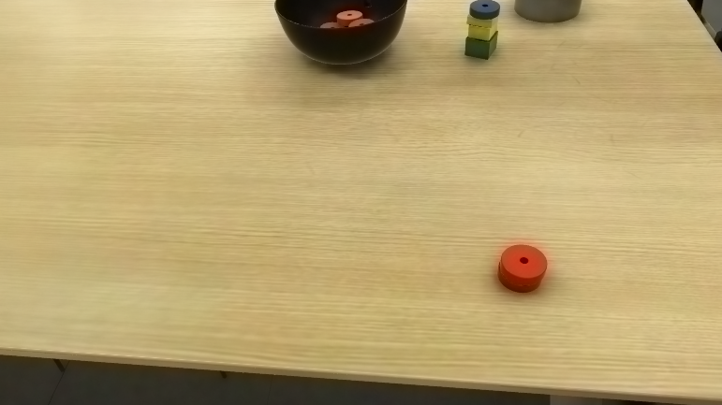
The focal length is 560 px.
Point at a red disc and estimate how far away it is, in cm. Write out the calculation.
Pixel: (517, 267)
Opposite edges: (500, 261), (546, 268)
Apparent size = sqrt((546 - 500)^2 + (268 - 261)^2) = 47 px
Physical size ≈ 3.7 cm
Distance = focal length * physical size / apparent size = 560 * 3.7 / 47 = 44.1 cm
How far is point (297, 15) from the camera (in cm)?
77.2
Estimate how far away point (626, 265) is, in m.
0.47
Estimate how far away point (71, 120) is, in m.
0.67
